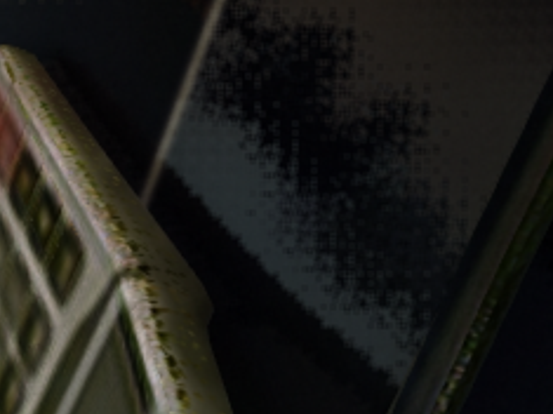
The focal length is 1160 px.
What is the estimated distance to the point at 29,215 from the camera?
0.270 m

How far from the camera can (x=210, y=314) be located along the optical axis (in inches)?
9.15

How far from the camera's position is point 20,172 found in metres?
0.277

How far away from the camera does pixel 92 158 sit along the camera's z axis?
267mm

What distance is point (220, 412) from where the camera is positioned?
0.646 feet

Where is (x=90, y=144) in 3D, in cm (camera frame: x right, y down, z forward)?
(-4.4, -1.5, 27.4)

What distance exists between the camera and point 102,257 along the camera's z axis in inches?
9.31

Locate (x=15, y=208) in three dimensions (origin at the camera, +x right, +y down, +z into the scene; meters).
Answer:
(-0.063, 0.000, 0.277)

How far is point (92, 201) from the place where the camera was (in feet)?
0.815

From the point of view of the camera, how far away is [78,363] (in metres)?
0.235

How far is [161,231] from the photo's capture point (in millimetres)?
250

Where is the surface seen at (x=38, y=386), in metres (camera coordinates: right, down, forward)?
(-0.052, 0.040, 0.251)
